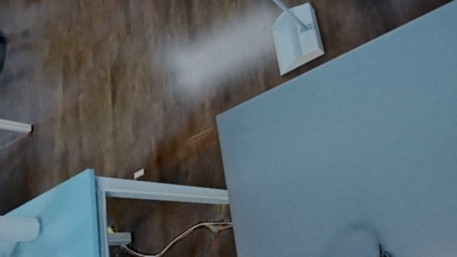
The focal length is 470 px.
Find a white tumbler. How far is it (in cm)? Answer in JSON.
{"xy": [28, 228], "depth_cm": 160.1}
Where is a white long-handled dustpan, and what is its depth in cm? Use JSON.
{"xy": [289, 41], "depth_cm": 216.5}
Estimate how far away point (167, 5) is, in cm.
277.1
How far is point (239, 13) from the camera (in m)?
2.404
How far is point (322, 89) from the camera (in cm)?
108.5
